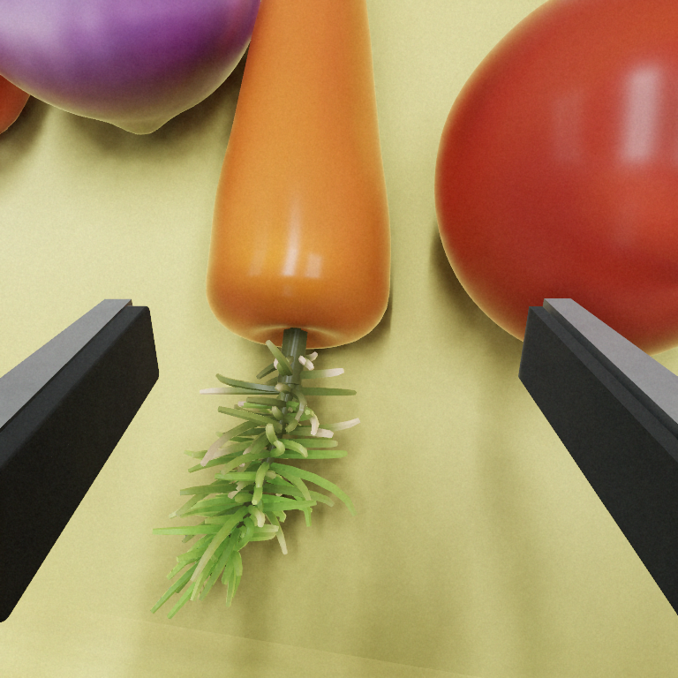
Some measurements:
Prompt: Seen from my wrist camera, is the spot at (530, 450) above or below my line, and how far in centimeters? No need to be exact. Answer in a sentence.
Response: Move 5 cm down.

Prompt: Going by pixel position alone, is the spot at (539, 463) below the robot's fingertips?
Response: Yes.

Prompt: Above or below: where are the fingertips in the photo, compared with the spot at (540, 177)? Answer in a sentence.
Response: The fingertips appear below the spot at (540, 177) in the photo.

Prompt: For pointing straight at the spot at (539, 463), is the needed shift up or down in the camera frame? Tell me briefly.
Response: Should be down.

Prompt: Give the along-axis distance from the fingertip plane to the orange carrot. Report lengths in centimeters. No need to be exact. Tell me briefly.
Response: 4 cm ahead.

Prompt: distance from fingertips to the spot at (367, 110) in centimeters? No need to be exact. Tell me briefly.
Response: About 8 cm straight-line.

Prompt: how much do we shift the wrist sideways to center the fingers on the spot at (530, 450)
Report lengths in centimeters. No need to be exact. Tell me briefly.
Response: For the spot at (530, 450): 5 cm right.

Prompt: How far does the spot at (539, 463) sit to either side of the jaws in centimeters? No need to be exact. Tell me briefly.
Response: From here, 5 cm right.

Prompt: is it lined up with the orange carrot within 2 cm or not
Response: Yes.

